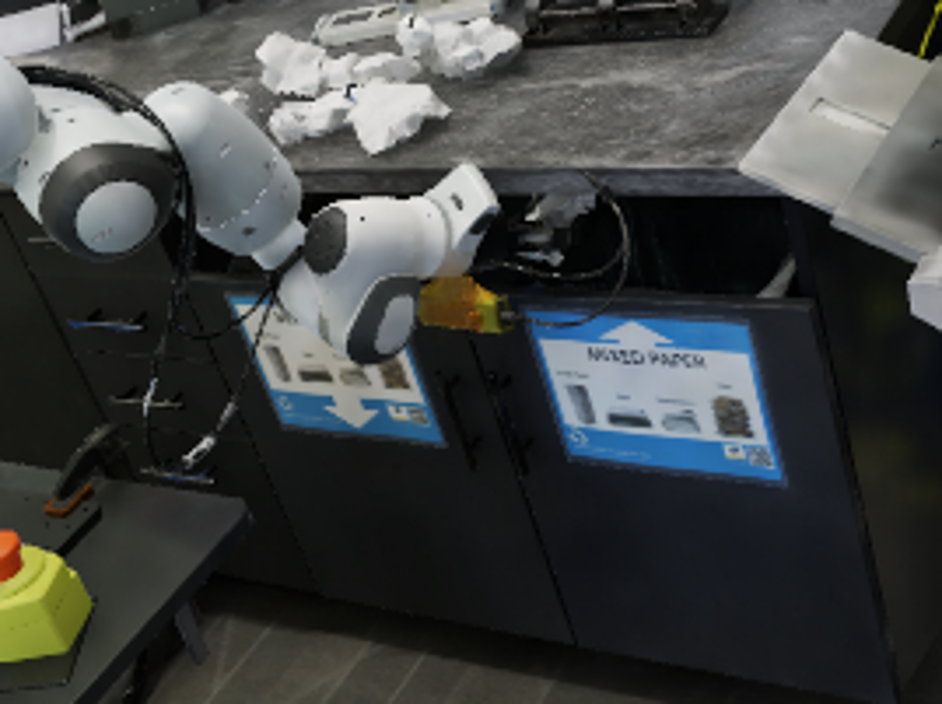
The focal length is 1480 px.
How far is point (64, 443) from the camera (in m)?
2.417
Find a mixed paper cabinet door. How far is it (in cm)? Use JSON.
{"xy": [667, 460], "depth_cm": 176.6}
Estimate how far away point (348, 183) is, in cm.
175.1
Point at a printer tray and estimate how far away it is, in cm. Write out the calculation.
Position in the image: (814, 138)
Edges: (795, 91), (878, 146)
Size in pixels = sqrt((878 - 795)**2 + (146 - 91)**2) = 100 px
Actual size ~ 9.8 cm
Distance = focal length * actual size / size in pixels = 1480 * 9.8 / 100 = 145.0 cm
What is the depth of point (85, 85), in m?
1.289
